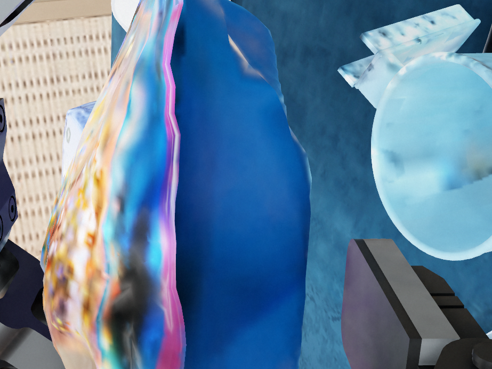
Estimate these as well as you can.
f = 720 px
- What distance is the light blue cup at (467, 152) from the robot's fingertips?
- 22.0 cm, roughly.
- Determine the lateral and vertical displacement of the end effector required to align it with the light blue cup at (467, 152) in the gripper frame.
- You'd move 12.3 cm right and 2.6 cm down.
